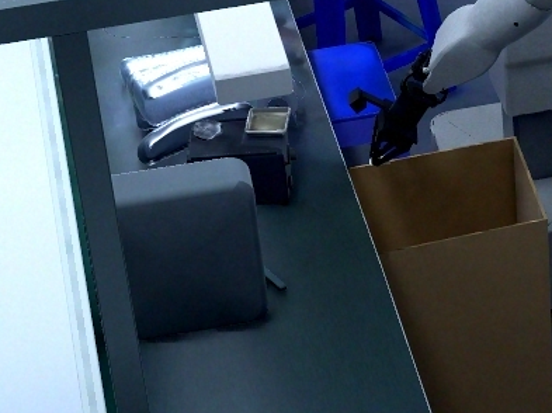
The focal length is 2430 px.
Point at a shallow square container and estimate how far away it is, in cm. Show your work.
Location: (263, 124)
Endpoints: (247, 121), (287, 121)
Apparent span = 287 - 247 = 40 px
Real span: about 6.7 cm
Depth = focal length * real span / apparent span = 2430 * 6.7 / 40 = 407.0 cm
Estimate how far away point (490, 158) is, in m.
4.59
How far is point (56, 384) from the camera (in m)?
2.87
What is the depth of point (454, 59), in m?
4.22
